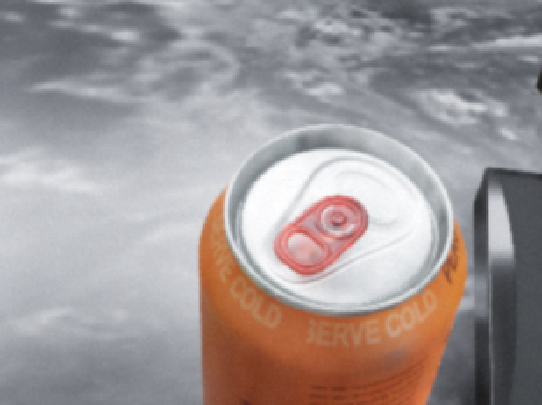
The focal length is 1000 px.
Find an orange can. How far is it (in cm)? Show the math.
Pixel: (323, 225)
Edges: (199, 329), (450, 329)
Size in pixels = 450 - 199 = 251 px
Actual size ≈ 6.2 cm
Depth = focal length * actual size / size in pixels = 1000 * 6.2 / 251 = 24.7 cm
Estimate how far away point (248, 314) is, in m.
0.226
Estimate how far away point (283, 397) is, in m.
0.237
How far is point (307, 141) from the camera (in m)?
0.253
